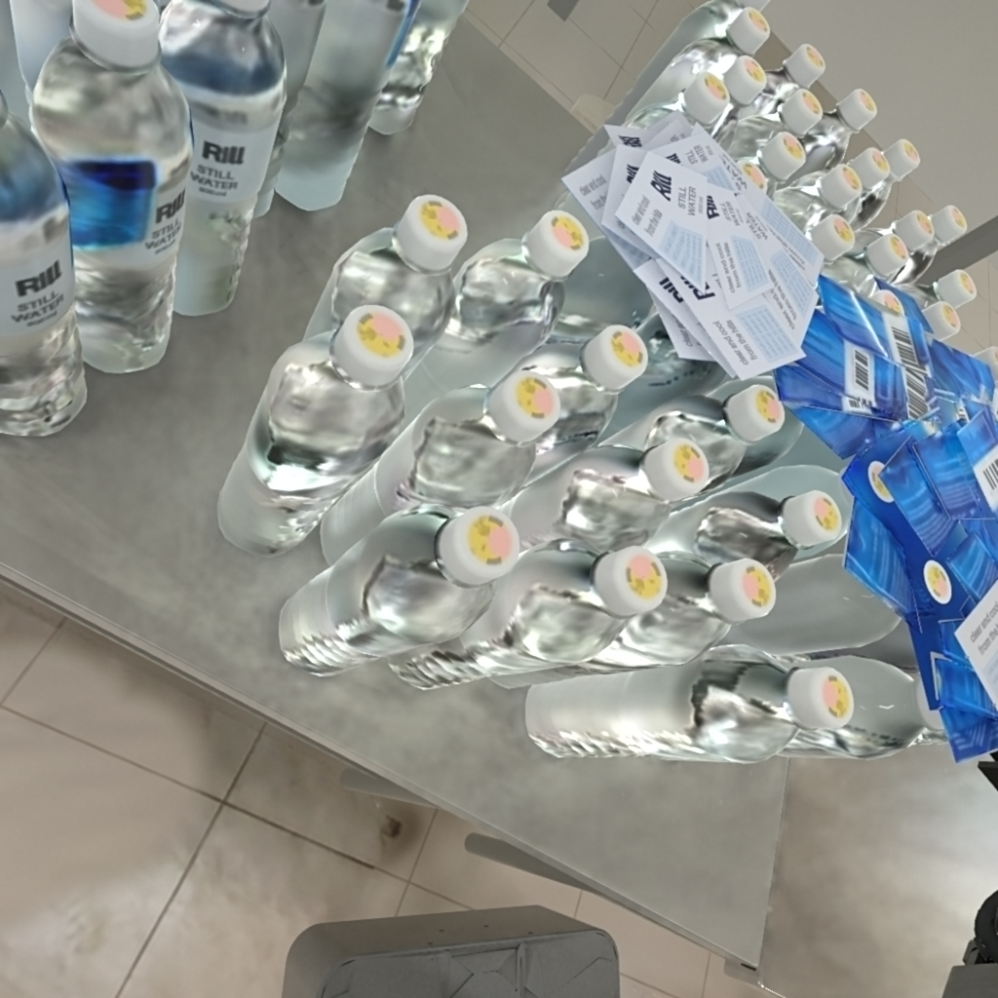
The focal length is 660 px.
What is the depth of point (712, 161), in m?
0.377
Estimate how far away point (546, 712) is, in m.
0.474
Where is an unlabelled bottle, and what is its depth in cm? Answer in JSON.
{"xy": [358, 371], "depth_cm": 25.4}
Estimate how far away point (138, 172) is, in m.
0.284
